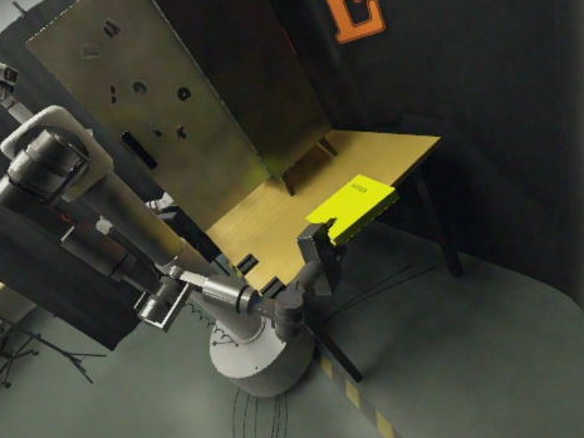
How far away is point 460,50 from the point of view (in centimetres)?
93.2

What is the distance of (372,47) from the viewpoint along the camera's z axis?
1.10 m

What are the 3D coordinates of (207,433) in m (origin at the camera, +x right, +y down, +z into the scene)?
(-0.448, 1.116, 1.536)

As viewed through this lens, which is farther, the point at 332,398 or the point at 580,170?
the point at 332,398

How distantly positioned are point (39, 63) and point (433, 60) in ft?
6.68

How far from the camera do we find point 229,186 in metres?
1.16

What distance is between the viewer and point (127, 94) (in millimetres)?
894

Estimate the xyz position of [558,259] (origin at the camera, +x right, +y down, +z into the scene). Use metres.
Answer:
(0.901, 0.142, 1.217)

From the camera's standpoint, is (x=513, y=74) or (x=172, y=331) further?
(x=172, y=331)

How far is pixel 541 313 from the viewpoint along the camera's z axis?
4.333ft

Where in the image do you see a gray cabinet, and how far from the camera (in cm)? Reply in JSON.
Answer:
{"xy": [234, 93], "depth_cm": 103.0}

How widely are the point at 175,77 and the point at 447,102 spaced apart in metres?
0.87

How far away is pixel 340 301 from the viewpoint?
1.76m

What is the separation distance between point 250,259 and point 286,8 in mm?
981

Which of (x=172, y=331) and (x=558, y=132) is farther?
(x=172, y=331)

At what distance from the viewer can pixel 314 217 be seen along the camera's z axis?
1058 millimetres

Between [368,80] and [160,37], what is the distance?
0.76 meters

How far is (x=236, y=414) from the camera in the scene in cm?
154.3
